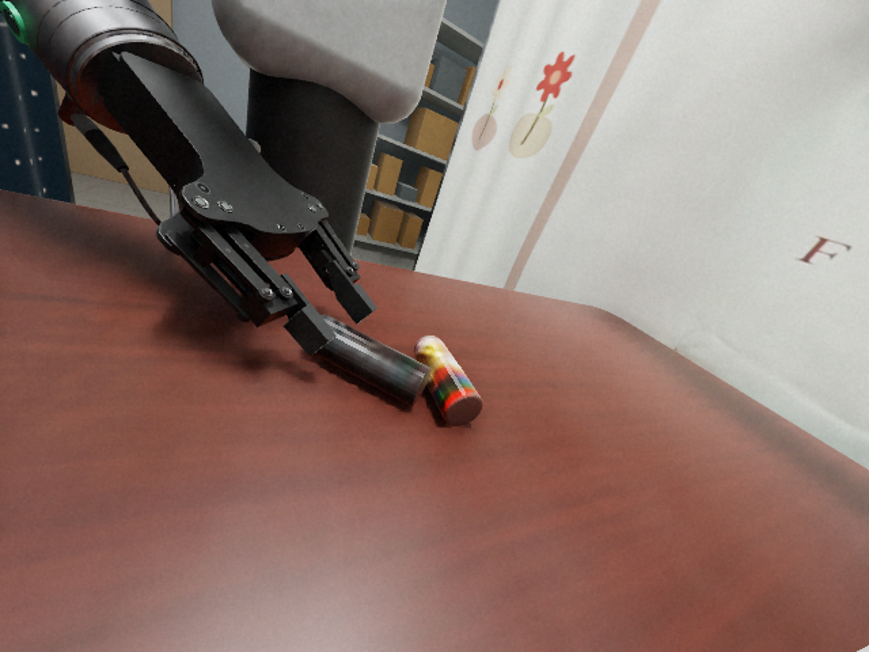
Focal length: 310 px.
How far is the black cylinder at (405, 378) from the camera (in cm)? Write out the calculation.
True size ≈ 2.9 cm
Edges: (374, 363), (424, 388)
Apparent size = √((424 − 374)² + (388 − 363)²) = 56 px
Distance from the camera = focal length × true size / apparent size = 310 × 2.9 / 56 = 16.1 cm
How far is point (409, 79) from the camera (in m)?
0.290
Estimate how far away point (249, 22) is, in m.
0.236
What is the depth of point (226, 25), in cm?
24.2
